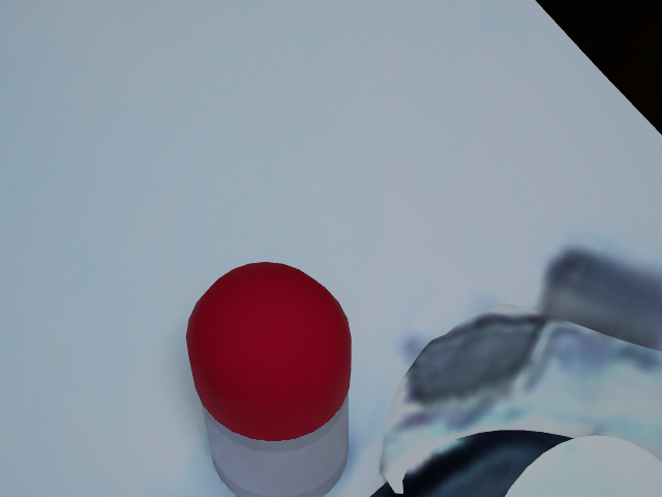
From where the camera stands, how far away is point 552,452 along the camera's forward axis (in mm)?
425

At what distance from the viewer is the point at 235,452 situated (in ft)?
1.36

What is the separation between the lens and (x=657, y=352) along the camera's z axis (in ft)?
1.50

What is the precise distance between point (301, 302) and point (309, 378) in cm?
1.6

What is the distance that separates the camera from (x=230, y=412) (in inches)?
15.28

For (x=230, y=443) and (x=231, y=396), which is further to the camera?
(x=230, y=443)

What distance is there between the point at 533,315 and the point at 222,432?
100 millimetres

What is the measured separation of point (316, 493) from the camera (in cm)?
43.8

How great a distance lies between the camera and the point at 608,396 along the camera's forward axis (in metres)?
0.45

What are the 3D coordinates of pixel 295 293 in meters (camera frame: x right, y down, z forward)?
(-0.008, 0.009, 0.379)

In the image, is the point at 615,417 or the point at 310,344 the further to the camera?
the point at 615,417

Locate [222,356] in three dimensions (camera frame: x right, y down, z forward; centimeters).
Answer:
(-2.3, 2.3, 37.5)

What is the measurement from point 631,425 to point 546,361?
28 mm

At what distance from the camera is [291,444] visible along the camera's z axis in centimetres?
40.2

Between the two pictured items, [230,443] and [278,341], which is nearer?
[278,341]

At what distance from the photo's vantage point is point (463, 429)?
0.45 meters

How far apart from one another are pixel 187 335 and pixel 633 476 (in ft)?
0.37

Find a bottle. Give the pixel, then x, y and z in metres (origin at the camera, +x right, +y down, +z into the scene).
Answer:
[268,434], at (-0.014, 0.041, 0.394)
